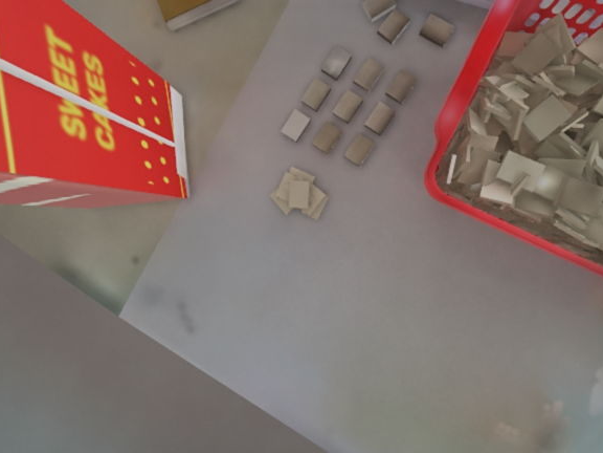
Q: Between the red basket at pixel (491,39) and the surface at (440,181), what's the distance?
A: 18.3 cm
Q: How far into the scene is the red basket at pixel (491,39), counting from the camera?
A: 27.1 cm
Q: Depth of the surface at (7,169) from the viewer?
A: 27.6 cm
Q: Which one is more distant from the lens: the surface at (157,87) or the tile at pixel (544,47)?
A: the surface at (157,87)
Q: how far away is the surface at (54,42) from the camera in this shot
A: 32.6 cm
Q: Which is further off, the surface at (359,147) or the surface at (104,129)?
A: the surface at (359,147)
